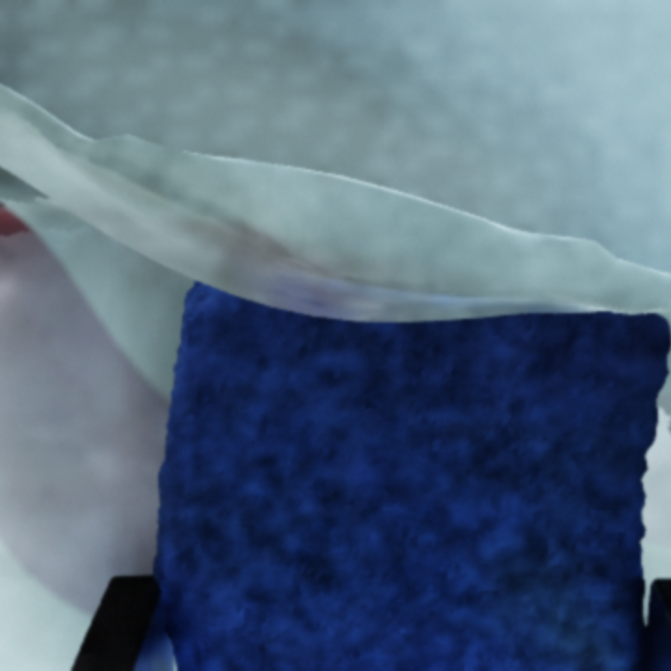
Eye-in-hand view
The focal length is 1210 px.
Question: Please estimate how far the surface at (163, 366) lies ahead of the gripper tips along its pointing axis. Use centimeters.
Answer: 0.8 centimeters

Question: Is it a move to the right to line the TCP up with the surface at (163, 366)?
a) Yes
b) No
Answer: b)

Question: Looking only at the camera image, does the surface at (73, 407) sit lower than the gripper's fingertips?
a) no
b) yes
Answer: a)

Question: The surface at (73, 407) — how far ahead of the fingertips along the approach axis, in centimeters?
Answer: 0.5 centimeters

